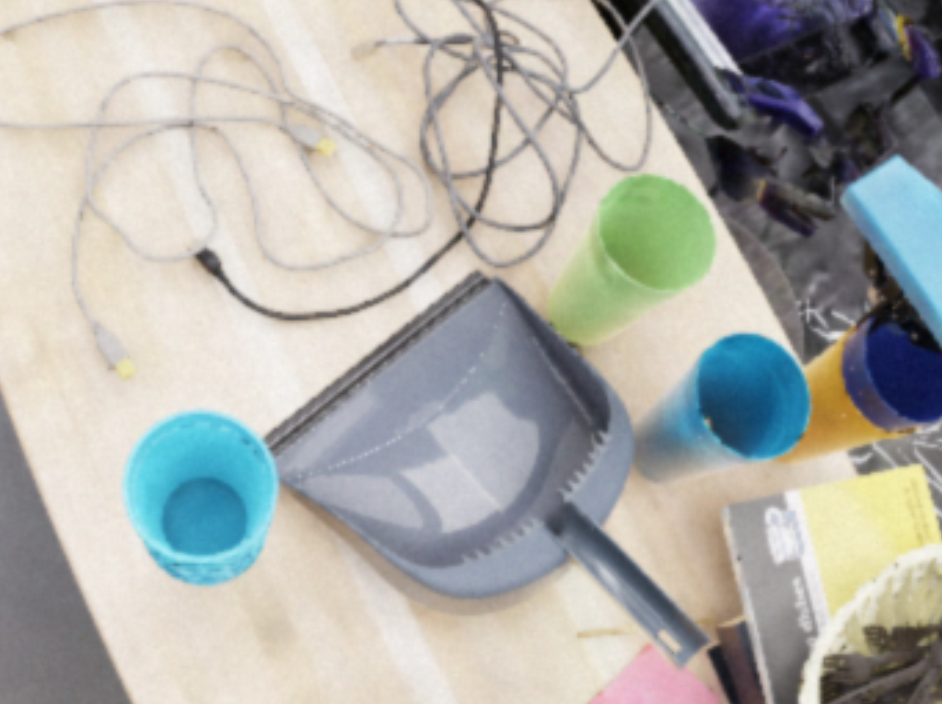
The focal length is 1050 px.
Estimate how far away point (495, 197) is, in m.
0.83
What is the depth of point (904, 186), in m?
0.51
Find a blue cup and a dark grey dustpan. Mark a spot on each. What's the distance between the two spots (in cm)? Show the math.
Blue cup: at (208, 509), depth ~ 59.5 cm
Dark grey dustpan: at (498, 503), depth ~ 76.0 cm
Gap across the image ~ 17.4 cm
Depth gap = 76.0 - 59.5 = 16.5 cm
Distance = sqrt(gap across the image**2 + depth gap**2) = sqrt(17.4**2 + 16.5**2) = 24.0 cm
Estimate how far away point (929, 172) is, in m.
2.22
